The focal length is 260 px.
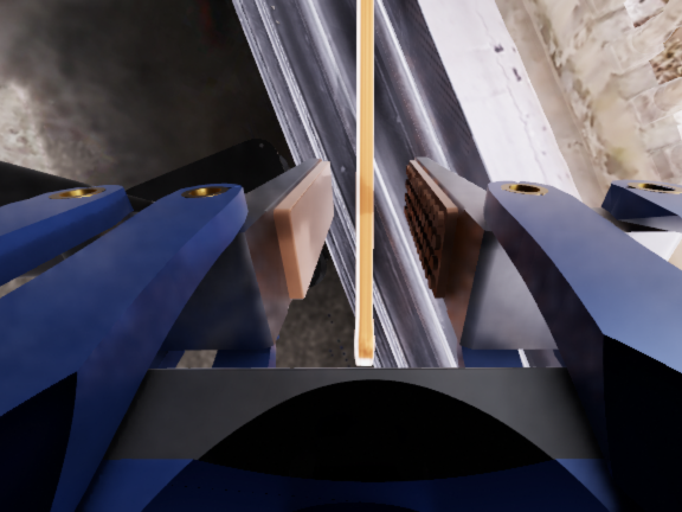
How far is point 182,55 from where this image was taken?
4.248ft

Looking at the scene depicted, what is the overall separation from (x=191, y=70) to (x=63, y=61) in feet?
1.958

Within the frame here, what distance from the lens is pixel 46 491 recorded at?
13 mm

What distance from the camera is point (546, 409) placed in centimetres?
1.3

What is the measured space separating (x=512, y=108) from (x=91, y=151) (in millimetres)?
1747

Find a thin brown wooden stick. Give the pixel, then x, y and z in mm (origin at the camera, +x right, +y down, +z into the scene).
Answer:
[365, 24], at (13, -100, 113)

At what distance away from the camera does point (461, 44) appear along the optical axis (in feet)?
0.455

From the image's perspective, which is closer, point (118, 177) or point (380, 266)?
point (380, 266)

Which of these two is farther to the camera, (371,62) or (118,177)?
(118,177)

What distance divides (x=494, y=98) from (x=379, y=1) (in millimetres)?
76

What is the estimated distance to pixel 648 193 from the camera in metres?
0.030

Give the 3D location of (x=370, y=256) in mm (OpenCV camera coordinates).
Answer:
(15, 0, 115)

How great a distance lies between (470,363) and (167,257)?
4.4cm

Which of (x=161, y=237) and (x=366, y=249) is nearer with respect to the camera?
(x=161, y=237)

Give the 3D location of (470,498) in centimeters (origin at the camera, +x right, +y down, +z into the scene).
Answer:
(0.7, 1.3, 1.4)

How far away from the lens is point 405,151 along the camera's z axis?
5.43 inches

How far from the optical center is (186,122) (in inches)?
50.62

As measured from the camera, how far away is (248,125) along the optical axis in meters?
1.245
